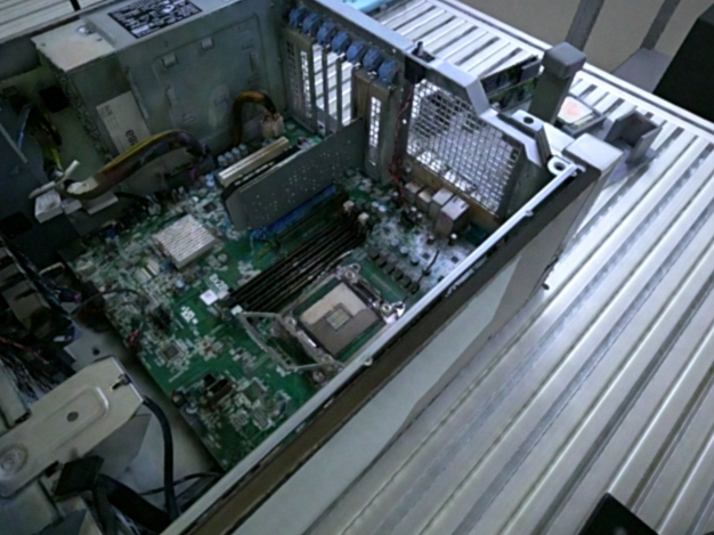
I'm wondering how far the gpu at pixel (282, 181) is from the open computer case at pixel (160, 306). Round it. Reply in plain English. That's roughly 6 inches.
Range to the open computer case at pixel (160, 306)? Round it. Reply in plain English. The depth is 16 inches.
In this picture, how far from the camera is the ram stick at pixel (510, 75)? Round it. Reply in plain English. Around 24 inches.
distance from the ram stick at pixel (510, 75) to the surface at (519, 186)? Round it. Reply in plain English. 12 inches
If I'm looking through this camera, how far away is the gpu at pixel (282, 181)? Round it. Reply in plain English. 17 inches, roughly.
